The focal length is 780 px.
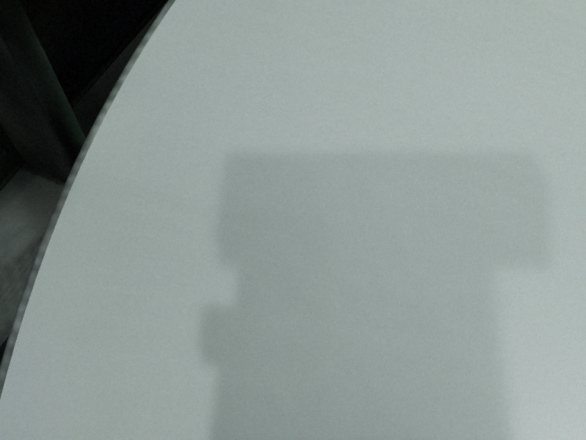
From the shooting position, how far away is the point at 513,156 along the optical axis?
271 mm

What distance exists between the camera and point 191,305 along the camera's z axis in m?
0.25

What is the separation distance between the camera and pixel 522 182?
0.27 m

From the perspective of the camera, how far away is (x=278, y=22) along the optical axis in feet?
1.00

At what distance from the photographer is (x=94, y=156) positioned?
0.28 m

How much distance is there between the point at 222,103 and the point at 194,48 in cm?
2.9

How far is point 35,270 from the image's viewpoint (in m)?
0.26

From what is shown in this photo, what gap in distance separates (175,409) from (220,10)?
0.16m

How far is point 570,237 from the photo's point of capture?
0.837ft

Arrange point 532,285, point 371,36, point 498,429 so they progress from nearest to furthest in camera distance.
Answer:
point 498,429, point 532,285, point 371,36

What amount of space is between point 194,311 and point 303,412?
47mm

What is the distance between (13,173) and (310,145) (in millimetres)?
1352

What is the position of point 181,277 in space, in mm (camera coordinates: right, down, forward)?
(-36, 19, 255)

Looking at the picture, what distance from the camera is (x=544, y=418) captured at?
228 mm

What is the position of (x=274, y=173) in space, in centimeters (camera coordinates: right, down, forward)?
(-0.6, -1.6, 27.2)

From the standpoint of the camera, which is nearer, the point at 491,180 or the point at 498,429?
the point at 498,429

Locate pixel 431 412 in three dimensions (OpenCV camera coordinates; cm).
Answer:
(4.1, 5.6, 23.0)

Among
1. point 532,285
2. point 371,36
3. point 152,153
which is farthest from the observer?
point 371,36

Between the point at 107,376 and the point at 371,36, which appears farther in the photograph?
the point at 371,36

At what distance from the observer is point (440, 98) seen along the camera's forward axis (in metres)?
0.28

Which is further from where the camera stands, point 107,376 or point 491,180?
point 491,180

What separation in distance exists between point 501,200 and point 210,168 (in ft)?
0.33
